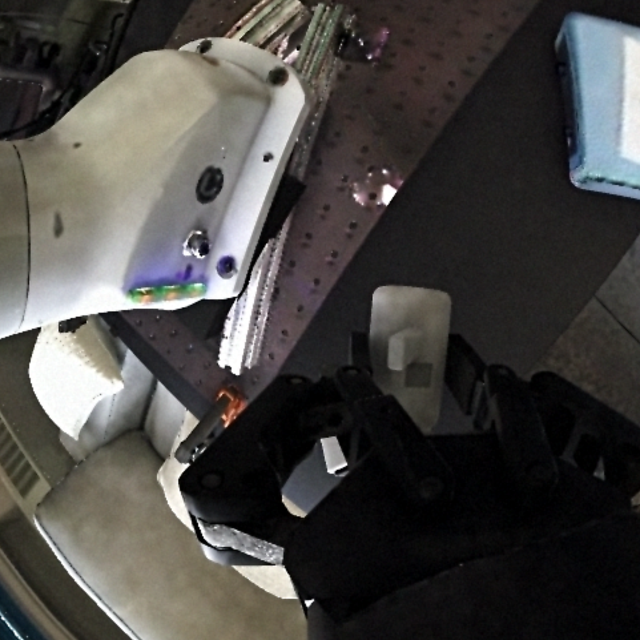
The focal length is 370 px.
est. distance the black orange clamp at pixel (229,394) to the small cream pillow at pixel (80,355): 60 cm
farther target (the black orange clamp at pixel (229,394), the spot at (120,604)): The spot at (120,604)
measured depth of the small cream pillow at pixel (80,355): 72 cm
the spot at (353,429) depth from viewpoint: 10 cm
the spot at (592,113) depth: 16 cm
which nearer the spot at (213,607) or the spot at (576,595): The spot at (576,595)
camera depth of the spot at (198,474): 7 cm
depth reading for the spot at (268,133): 22 cm
